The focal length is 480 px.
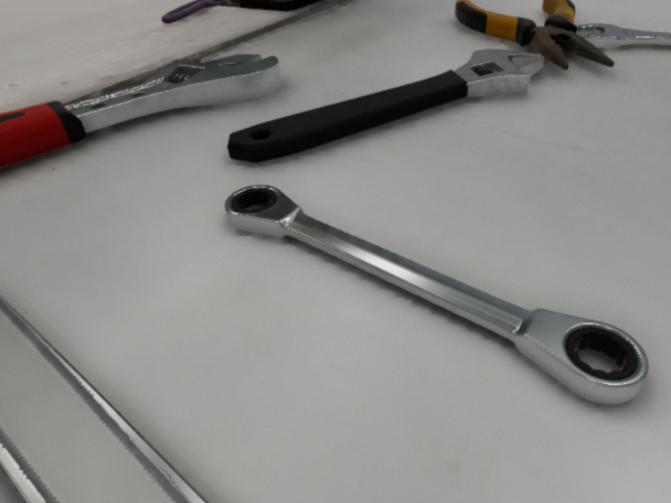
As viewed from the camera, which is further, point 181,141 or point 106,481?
point 181,141

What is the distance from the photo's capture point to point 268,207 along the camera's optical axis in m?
0.17

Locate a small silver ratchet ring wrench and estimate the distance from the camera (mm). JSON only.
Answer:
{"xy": [552, 329], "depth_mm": 121}

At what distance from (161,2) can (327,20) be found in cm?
21.3

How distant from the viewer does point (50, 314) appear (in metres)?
0.15

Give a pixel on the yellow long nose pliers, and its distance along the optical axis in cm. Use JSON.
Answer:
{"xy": [475, 15], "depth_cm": 34.6}

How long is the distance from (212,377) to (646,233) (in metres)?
0.14

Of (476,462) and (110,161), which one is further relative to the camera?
(110,161)

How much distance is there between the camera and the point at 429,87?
0.25 meters

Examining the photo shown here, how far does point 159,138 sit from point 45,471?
0.588 ft

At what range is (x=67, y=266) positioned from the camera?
0.17 m

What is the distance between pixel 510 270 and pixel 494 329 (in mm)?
29

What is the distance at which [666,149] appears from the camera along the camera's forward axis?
19.9 cm

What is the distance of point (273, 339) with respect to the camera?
0.445 ft

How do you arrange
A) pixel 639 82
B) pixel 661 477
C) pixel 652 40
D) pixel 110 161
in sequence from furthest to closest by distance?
pixel 652 40
pixel 639 82
pixel 110 161
pixel 661 477

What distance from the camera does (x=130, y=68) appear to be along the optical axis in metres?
0.33

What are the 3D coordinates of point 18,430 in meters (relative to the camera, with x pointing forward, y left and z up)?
(0.110, 0.069, -0.039)

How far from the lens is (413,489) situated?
0.333 ft

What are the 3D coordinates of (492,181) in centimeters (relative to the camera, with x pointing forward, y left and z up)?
(19.0, -6.3, 2.8)
